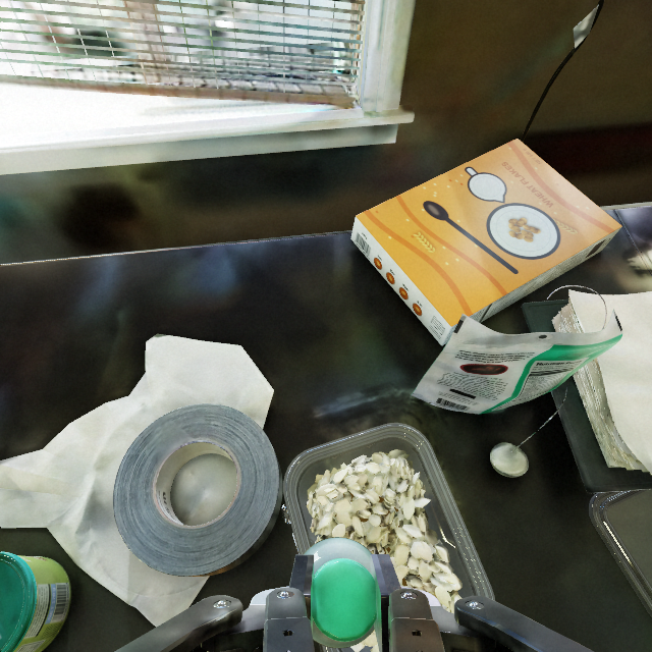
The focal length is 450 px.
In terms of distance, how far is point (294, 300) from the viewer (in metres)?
0.582

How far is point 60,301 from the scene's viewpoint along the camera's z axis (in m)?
0.578

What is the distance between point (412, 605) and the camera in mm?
132

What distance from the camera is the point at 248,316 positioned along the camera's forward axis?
57.0cm

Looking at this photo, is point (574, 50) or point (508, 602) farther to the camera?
point (574, 50)

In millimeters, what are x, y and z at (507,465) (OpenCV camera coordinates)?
(184, 141, 460)

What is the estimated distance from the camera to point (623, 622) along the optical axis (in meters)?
0.416

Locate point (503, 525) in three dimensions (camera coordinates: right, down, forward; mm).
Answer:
(179, 200, 455)

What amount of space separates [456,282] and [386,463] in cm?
23.2

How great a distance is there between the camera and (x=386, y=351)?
0.548 m

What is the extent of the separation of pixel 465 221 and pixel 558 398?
24.4 centimetres

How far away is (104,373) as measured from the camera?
20.89 inches

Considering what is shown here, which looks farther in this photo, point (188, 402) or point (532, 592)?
point (188, 402)

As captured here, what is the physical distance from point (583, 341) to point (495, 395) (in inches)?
4.63

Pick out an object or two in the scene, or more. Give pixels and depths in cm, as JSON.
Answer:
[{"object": "gray tape roll", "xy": [163, 536], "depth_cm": 40.4}, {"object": "white green food pouch", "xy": [457, 373], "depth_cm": 41.7}, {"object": "orange box", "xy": [485, 232], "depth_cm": 57.3}]

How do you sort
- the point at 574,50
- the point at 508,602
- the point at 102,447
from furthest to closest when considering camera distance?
1. the point at 574,50
2. the point at 102,447
3. the point at 508,602

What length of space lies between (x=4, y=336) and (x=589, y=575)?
2.274 ft

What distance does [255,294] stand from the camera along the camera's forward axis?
586 millimetres
